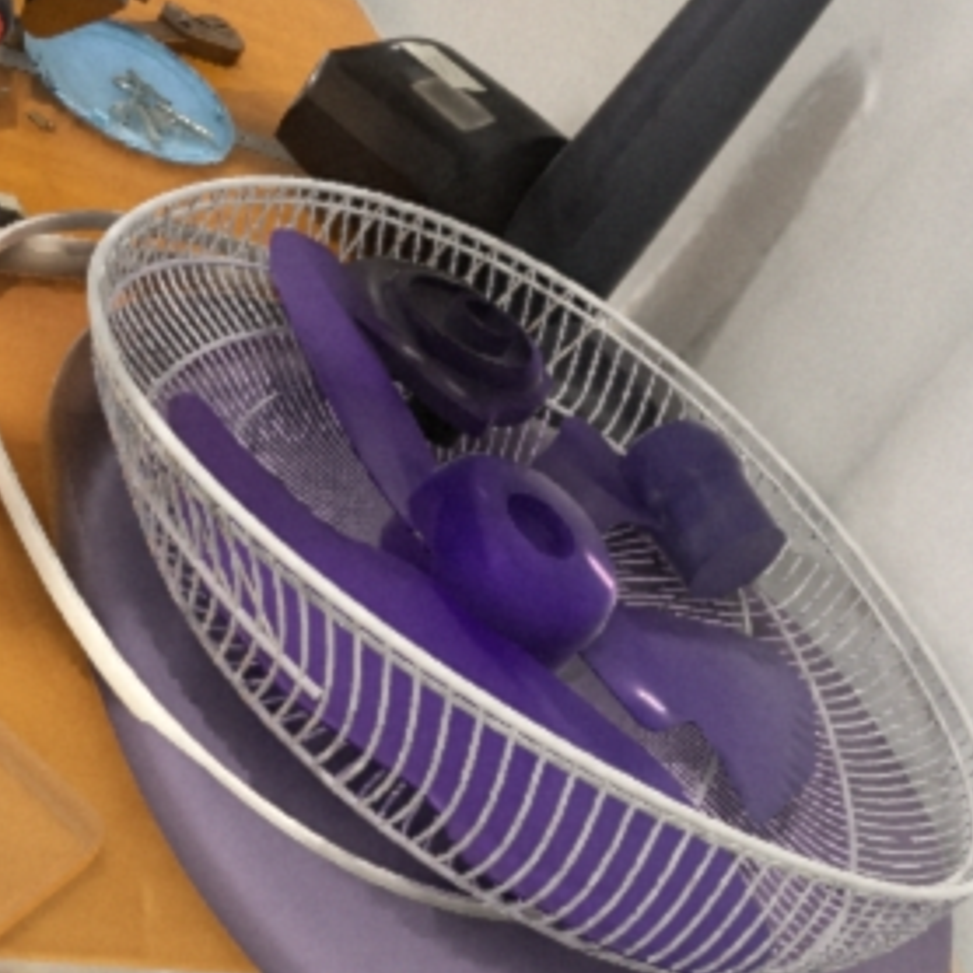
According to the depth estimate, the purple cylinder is 76.6 cm from the camera.
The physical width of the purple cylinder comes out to 5.6 cm.
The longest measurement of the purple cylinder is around 8.7 cm.
